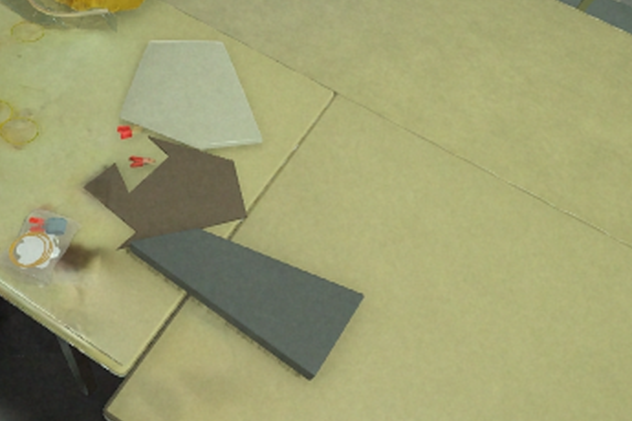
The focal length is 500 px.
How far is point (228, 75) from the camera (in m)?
0.765
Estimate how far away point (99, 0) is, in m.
0.788
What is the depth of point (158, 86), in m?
0.725
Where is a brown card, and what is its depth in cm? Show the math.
Location: (193, 191)
Endpoints: (100, 201), (236, 167)
Apparent size = √((236 - 100)² + (201 - 167)²) = 140 px
Physical size ≈ 18.1 cm
Depth = focal length × physical size / apparent size = 500 × 18.1 / 140 = 64.6 cm
